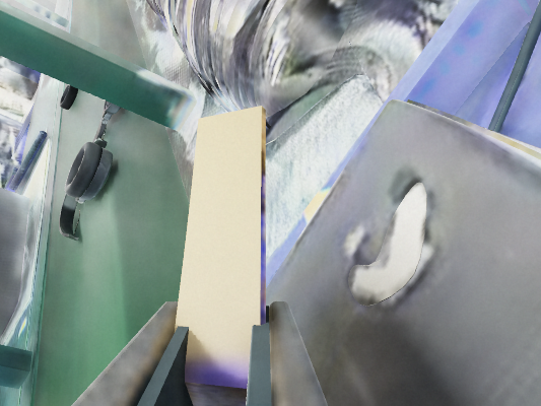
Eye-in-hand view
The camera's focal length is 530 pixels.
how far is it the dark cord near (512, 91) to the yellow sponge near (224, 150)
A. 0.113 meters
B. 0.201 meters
B.
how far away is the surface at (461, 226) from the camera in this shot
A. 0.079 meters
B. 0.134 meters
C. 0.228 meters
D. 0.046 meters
B.
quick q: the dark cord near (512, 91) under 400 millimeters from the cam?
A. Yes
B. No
A.
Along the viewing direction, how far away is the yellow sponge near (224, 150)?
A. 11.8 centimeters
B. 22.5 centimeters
A.
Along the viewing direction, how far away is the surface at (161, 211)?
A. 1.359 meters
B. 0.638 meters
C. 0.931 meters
B.
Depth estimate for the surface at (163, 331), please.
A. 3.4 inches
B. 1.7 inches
A.
